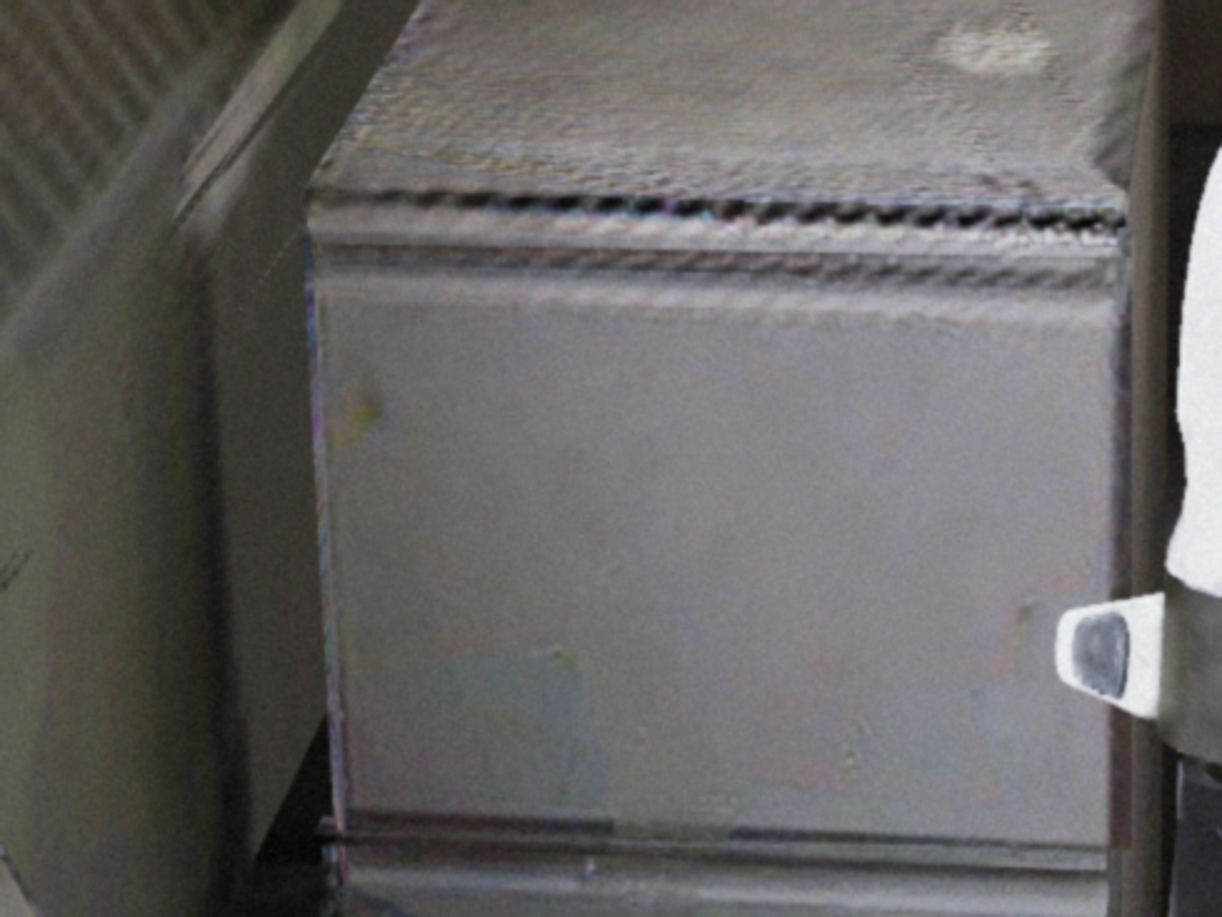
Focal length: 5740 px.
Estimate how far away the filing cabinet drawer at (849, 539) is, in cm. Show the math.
True span ≈ 38.0 cm
Opposite edges: (330, 536), (1134, 541)
Span in the image = √((1134 − 330)² + (541 − 536)²) = 804 px
Distance = focal length × true span / span in the image = 5740 × 38.0 / 804 = 271.3 cm
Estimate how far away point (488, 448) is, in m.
2.692
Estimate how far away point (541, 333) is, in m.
2.668
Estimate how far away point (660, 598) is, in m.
2.714
